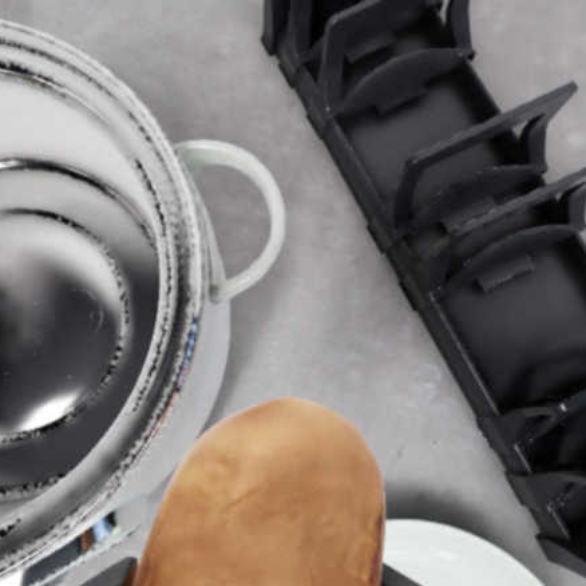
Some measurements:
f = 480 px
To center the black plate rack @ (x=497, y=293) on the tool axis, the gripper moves 17 cm to the right and 7 cm up.
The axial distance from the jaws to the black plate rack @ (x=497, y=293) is 19 cm.
